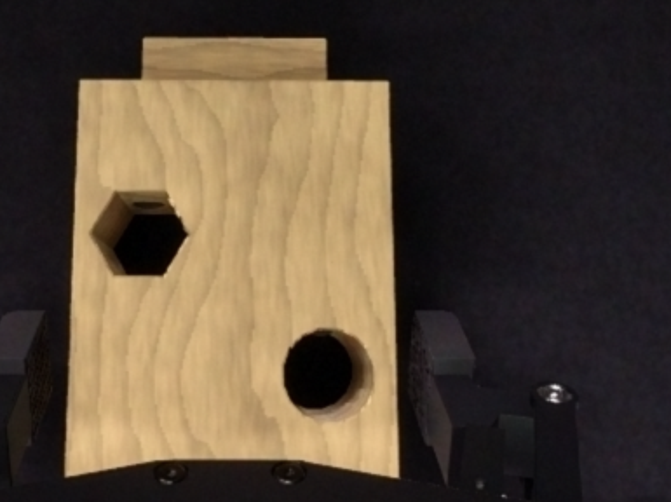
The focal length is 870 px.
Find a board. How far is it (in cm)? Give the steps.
Location: (222, 159)
Edge pixels: (73, 257), (393, 257)
Size in pixels = 393 - 73 = 320 px
Real size: about 5.8 cm
Depth = focal length * real size / size in pixels = 870 * 5.8 / 320 = 15.8 cm
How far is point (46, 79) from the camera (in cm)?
19.5
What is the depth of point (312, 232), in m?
0.159
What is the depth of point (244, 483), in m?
0.116
